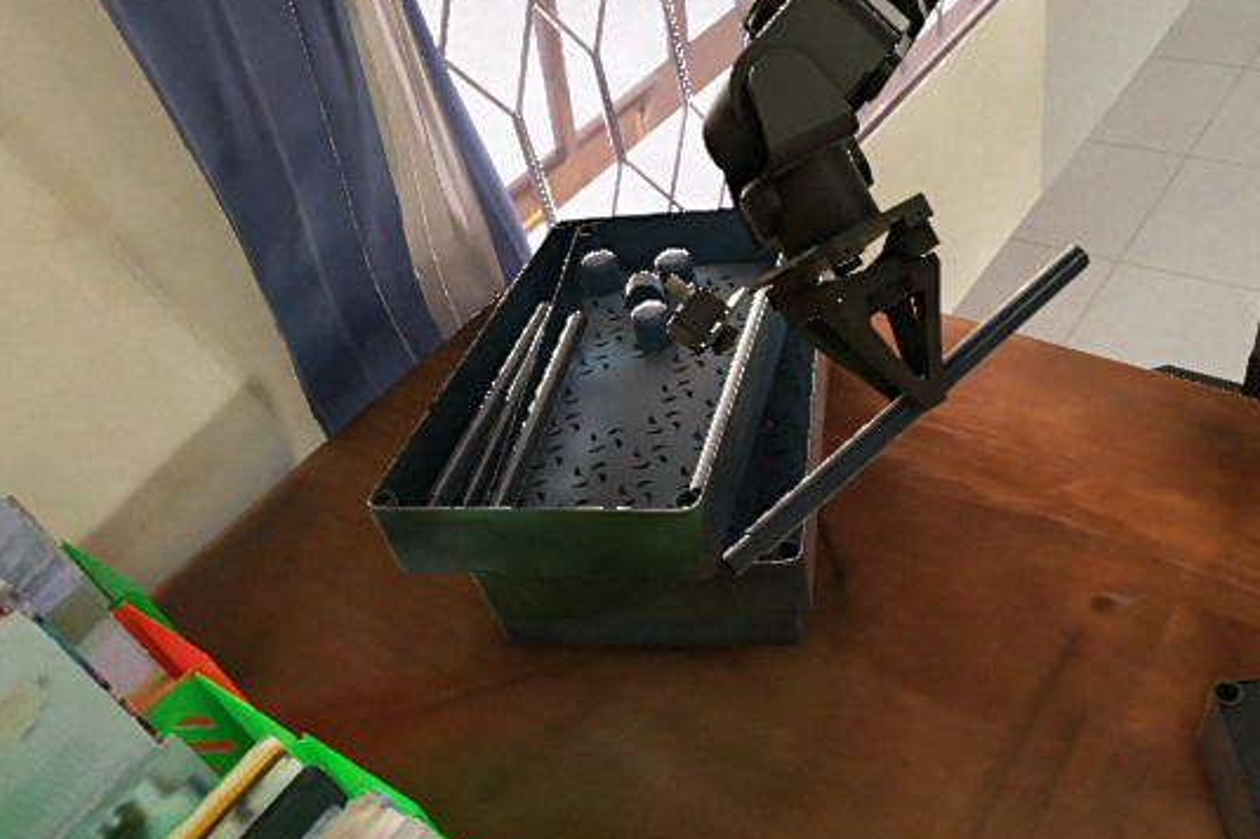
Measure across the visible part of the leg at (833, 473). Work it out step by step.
Actual size ≈ 13.5 cm
Edges: (728, 568), (913, 402)
Size in pixels = √((913 − 728)² + (568 − 402)²) = 249 px
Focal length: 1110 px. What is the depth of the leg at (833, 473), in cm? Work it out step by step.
Distance = focal length × actual size ÷ size in pixels = 1110 × 13.5 ÷ 249 = 60.2 cm
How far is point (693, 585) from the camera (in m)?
0.714
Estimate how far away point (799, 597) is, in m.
0.712
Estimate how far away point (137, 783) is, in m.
0.570
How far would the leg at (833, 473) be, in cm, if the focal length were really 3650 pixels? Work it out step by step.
Distance = focal length × actual size ÷ size in pixels = 3650 × 13.5 ÷ 249 = 197.9 cm
